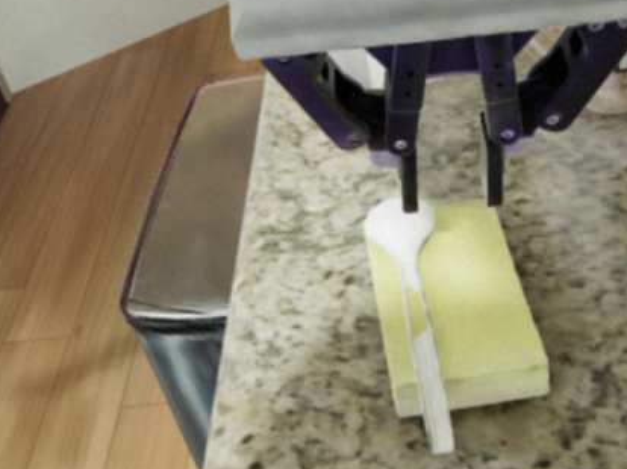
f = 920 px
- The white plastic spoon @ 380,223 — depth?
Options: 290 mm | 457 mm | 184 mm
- 457 mm
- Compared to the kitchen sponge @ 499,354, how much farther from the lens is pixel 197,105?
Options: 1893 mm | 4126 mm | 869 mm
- 869 mm
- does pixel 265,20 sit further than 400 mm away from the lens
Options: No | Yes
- No
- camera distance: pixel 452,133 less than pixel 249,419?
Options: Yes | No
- No
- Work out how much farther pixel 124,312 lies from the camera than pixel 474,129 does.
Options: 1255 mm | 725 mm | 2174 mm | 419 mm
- 419 mm
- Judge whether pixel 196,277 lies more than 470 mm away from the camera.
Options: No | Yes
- Yes
